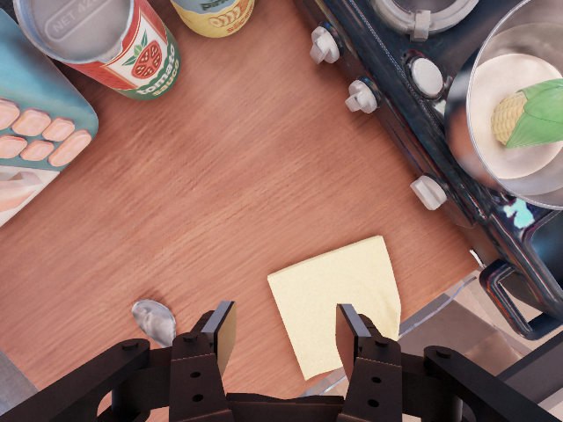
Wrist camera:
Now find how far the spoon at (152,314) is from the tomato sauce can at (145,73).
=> Approx. 200 millimeters
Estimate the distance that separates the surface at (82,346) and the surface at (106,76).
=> Approx. 237 millimeters
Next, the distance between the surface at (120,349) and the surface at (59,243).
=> Approx. 219 millimeters
